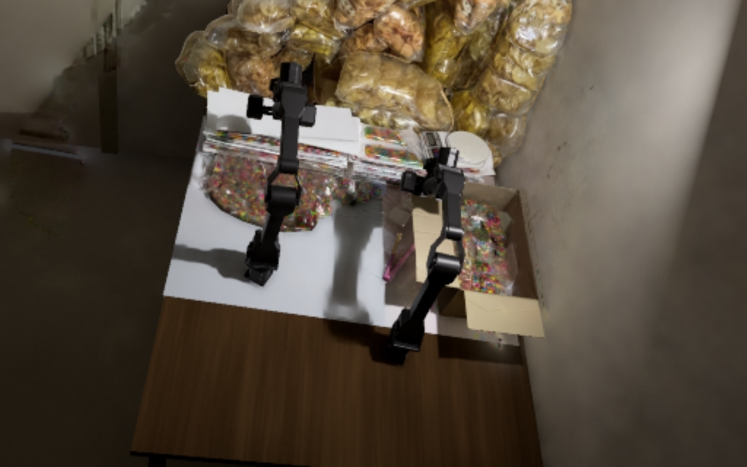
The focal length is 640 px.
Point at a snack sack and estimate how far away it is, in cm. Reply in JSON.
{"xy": [372, 114], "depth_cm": 218.0}
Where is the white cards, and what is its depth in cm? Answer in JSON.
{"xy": [331, 143], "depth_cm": 205.1}
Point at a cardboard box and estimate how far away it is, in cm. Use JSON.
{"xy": [518, 307], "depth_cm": 187.9}
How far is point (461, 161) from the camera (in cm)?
213.6
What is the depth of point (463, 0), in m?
2.055
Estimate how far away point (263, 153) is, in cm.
206.6
